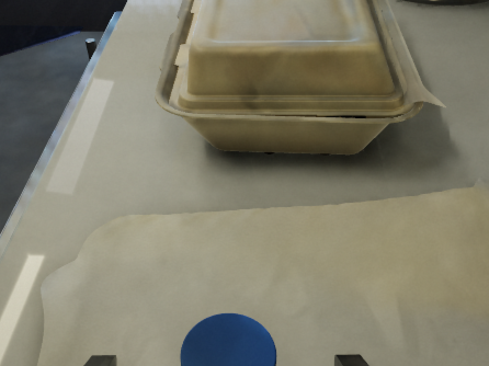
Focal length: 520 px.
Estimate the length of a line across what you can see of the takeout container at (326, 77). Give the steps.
True size ≈ 15.5 cm
Opposite edges: (160, 77), (419, 77)
Apparent size = 419 - 160 = 259 px
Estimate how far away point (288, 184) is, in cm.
30.4
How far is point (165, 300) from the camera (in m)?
0.24
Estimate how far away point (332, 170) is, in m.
0.31
